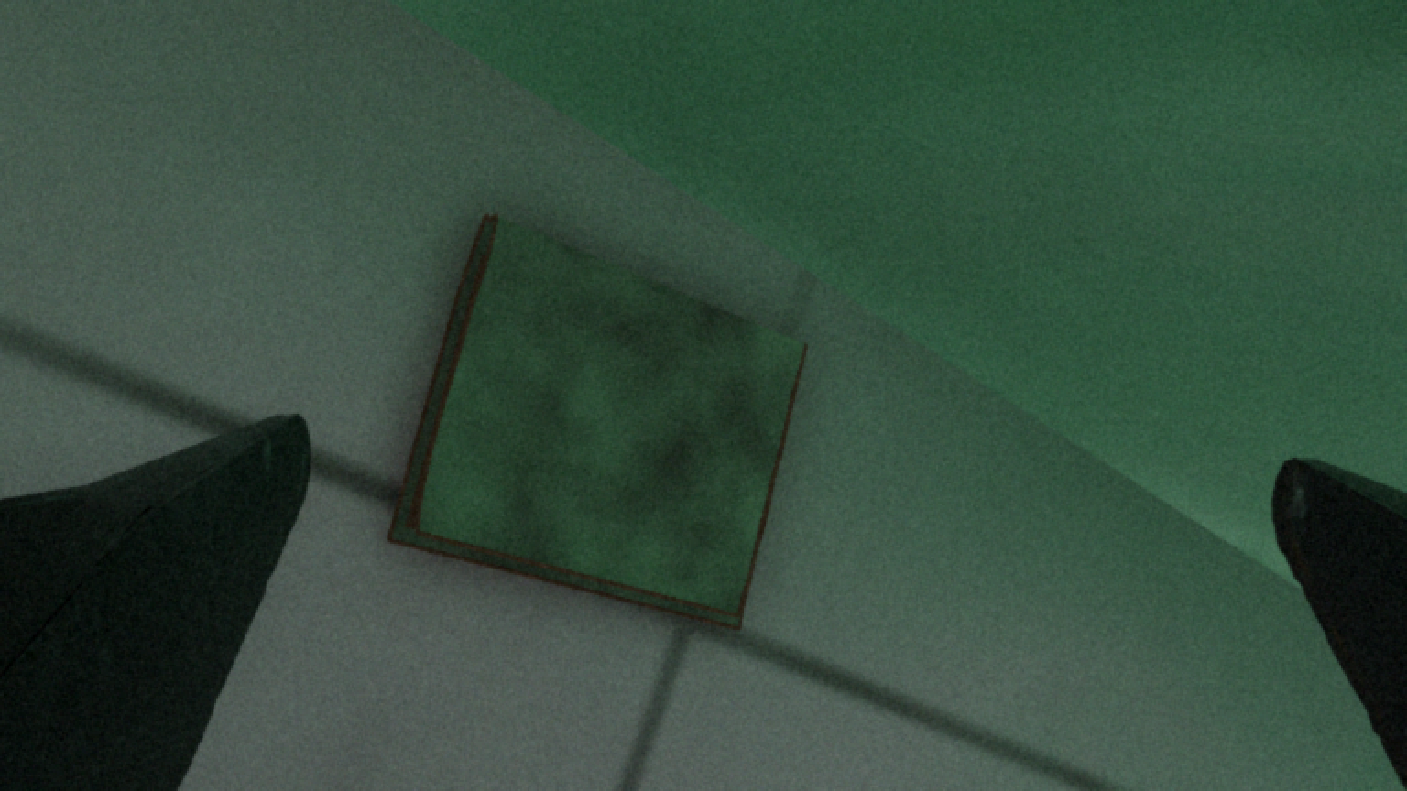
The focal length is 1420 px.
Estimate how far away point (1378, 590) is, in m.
0.11
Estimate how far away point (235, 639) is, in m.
0.11
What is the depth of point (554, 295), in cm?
21.9
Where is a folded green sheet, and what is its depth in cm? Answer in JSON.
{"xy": [588, 403], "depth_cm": 22.3}
